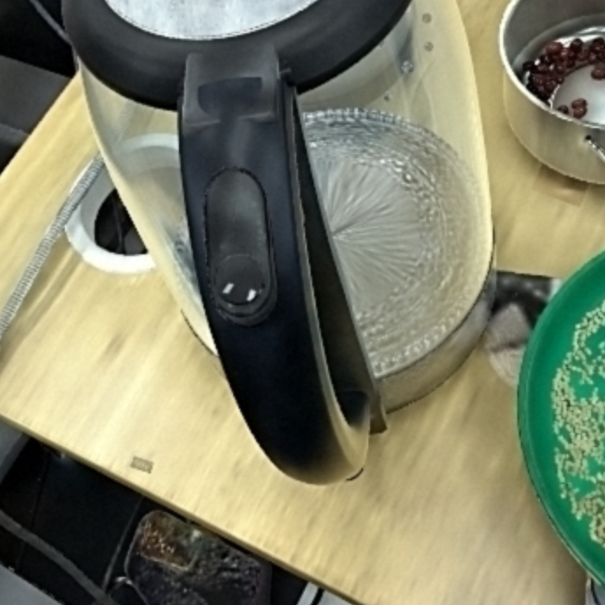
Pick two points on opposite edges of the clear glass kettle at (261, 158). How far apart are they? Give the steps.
Actual size ≈ 13.4 cm
Endpoints: (130, 214), (473, 70)
Apparent size = √((473 - 130)² + (214 - 70)²) = 372 px
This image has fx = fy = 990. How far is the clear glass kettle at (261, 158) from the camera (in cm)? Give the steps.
Distance = focal length × actual size / apparent size = 990 × 13.4 / 372 = 35.7 cm
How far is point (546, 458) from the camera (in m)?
0.409
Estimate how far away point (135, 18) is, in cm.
30.5
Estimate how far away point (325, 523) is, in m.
0.447
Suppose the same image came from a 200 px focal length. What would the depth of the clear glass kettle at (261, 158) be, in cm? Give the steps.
Distance = focal length × actual size / apparent size = 200 × 13.4 / 372 = 7.2 cm
